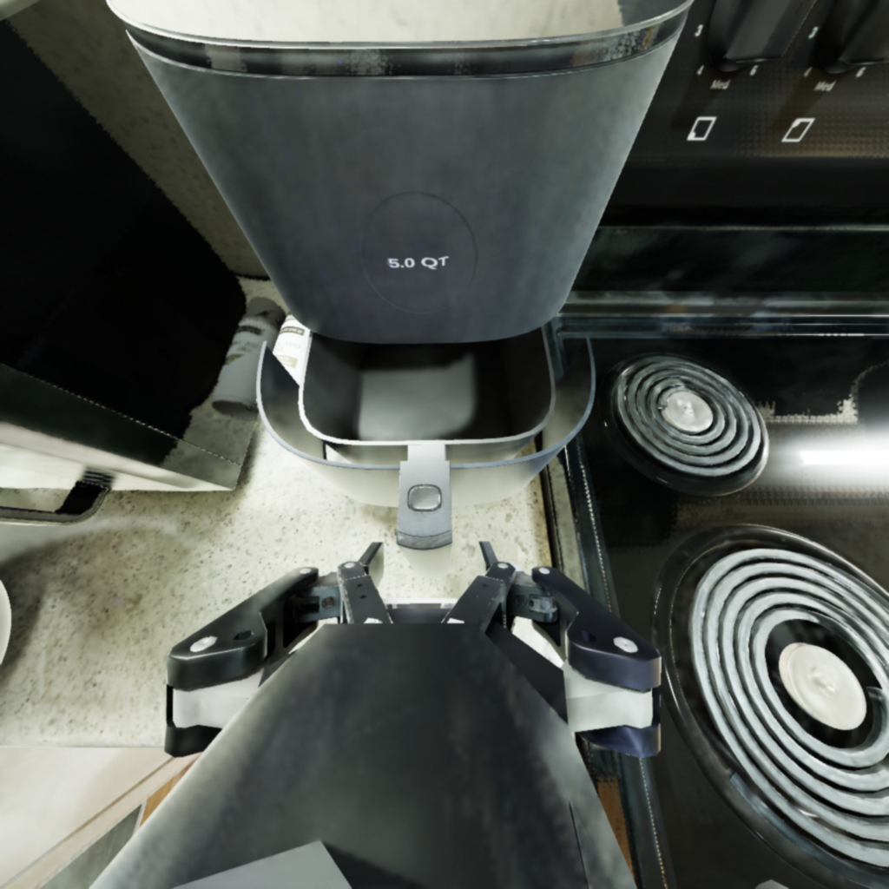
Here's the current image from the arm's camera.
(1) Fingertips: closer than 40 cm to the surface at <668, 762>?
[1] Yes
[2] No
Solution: 1
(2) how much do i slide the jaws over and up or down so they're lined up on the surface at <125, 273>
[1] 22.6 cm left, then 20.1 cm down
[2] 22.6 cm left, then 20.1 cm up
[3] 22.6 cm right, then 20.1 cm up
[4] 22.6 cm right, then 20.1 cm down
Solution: 2
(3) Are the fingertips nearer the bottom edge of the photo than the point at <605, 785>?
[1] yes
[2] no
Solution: 2
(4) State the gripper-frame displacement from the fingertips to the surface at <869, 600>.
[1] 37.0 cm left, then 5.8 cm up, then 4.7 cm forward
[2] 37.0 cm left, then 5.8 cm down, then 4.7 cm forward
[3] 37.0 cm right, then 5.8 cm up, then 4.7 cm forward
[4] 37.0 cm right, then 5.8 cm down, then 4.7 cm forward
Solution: 4
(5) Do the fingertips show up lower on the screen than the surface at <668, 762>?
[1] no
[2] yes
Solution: 1
